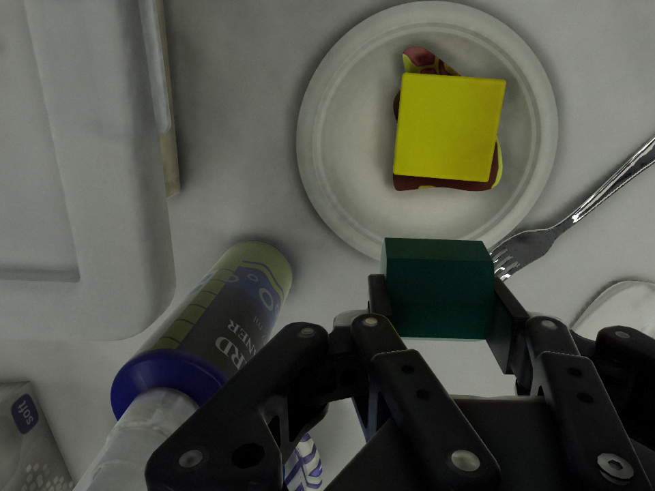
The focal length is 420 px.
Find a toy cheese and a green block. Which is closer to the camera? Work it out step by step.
Toy cheese: pixel (451, 142), depth ≈ 23.7 cm
Green block: pixel (419, 281), depth ≈ 15.3 cm
Compare the depths: 15.3 < 23.7
Answer: green block
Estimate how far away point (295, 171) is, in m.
0.270
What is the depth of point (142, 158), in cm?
12.2
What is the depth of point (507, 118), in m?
0.253
